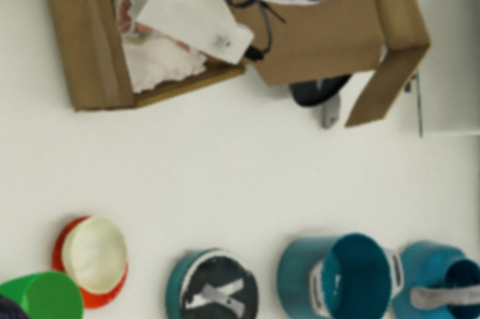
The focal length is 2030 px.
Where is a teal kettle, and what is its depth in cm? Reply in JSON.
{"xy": [452, 295], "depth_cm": 235.6}
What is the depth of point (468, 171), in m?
2.527
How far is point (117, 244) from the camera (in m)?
2.169
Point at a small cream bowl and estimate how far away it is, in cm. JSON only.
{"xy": [96, 241], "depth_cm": 217.4}
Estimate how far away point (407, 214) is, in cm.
246.2
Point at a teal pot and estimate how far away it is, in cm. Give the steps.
Pixel: (335, 279)
Edges: (276, 282), (403, 282)
Span in the image = 403 - 276 = 127 px
Real span ≈ 14.9 cm
Depth = focal length * real span / span in the image = 2030 * 14.9 / 127 = 238.2 cm
